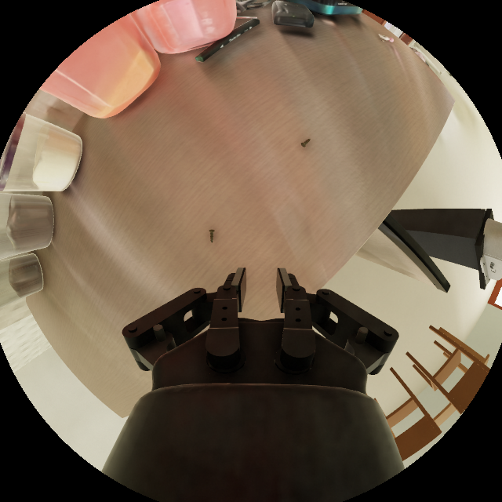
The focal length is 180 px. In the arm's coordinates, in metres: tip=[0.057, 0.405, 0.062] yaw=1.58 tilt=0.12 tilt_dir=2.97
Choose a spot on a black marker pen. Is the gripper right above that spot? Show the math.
Black marker pen: at (213, 48)
Spot straight below the gripper: (260, 267)
Offset right in the picture ~ -0.061 m
Offset up in the picture ~ 0.312 m
Picture right, in the arm's axes = (cos(yaw), sin(yaw)) = (cos(1.58), sin(1.58)) = (-0.009, 1.000)
Picture up, in the arm's axes = (-sin(yaw), cos(yaw)) = (-1.000, -0.009)
Move = offset right * picture right + offset up * picture up = -0.061 * (-0.009, 1.000) + 0.312 * (-1.000, -0.009) = (-0.311, -0.064) m
Goal = tip + move = (0.057, 0.405) + (-0.311, -0.064) = (-0.254, 0.341) m
Length of the move = sqrt((-0.311)**2 + (-0.064)**2) = 0.318 m
Lined up (within 0.02 m)? 0.318 >= 0.02, so no
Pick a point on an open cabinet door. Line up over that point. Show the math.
Open cabinet door: at (398, 243)
Spot straight below the gripper: (260, 267)
Offset right in the picture ~ 0.286 m
Offset up in the picture ~ 0.017 m
Picture right, in the arm's axes = (cos(yaw), sin(yaw)) = (cos(1.58), sin(1.58)) = (-0.009, 1.000)
Picture up, in the arm's axes = (-sin(yaw), cos(yaw)) = (-1.000, -0.009)
Move = offset right * picture right + offset up * picture up = 0.286 * (-0.009, 1.000) + 0.017 * (-1.000, -0.009) = (-0.020, 0.286) m
Goal = tip + move = (0.057, 0.405) + (-0.020, 0.286) = (0.037, 0.691) m
Length of the move = sqrt((-0.020)**2 + 0.286**2) = 0.287 m
Lined up to begin with (within 0.02 m)? 0.287 >= 0.02, so no
